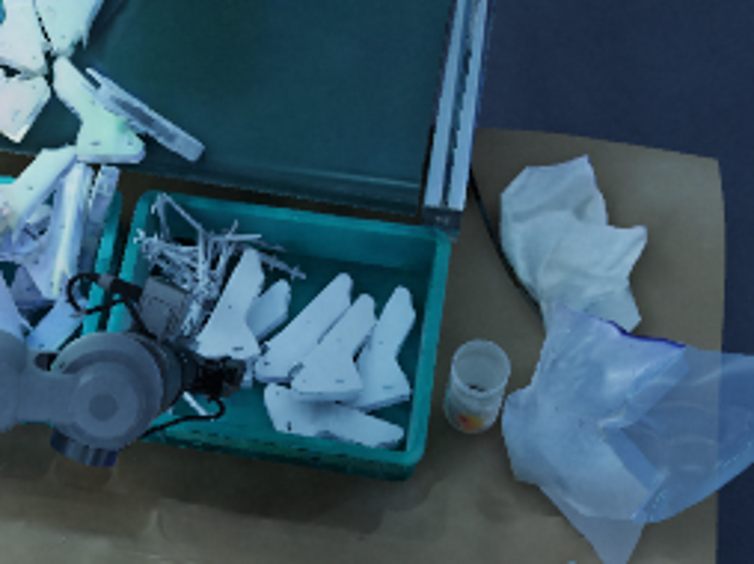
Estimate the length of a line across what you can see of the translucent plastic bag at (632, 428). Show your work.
True span ≈ 21.2 cm
Opposite edges: (531, 379), (733, 477)
Span in the image = √((733 − 531)² + (477 − 379)²) = 225 px
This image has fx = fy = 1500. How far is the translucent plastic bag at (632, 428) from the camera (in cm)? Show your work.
Depth = focal length × true span / span in the image = 1500 × 21.2 / 225 = 141.3 cm
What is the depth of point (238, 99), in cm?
165.0
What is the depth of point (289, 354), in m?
1.602
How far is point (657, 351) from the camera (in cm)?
149.1
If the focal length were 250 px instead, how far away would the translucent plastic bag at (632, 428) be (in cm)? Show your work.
Depth = focal length × true span / span in the image = 250 × 21.2 / 225 = 23.6 cm
